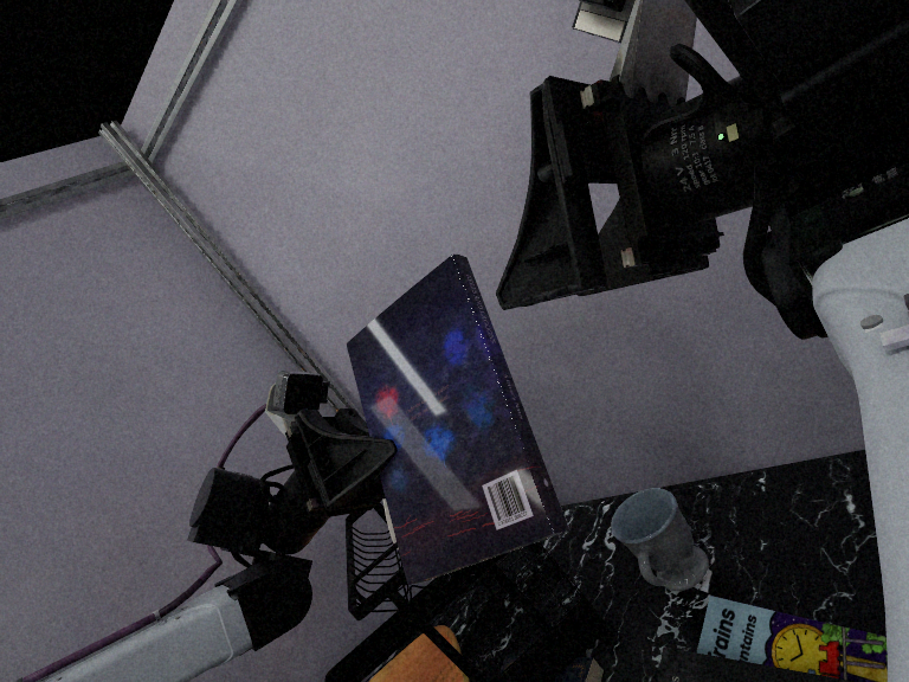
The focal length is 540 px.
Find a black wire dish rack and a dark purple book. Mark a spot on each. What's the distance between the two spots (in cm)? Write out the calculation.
Black wire dish rack: pixel (406, 623), depth ≈ 87.3 cm
Dark purple book: pixel (404, 368), depth ≈ 44.5 cm
Offset across the image ≈ 43.8 cm
Depth offset = 87.3 − 44.5 = 42.8 cm
Straight-line distance = √(offset across the image² + depth offset²) = √(43.8² + 42.8²) = 61.2 cm
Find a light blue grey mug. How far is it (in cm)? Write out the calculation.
Position in the image: (661, 546)
Opposite edges: (635, 555), (688, 526)
Size in pixels = √((688 − 635)² + (555 − 526)²) = 60 px
True size ≈ 7.2 cm
Depth = focal length × true size / size in pixels = 540 × 7.2 / 60 = 64.8 cm
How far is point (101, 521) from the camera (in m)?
0.767
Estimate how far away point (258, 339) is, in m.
1.028
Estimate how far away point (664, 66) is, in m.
0.274
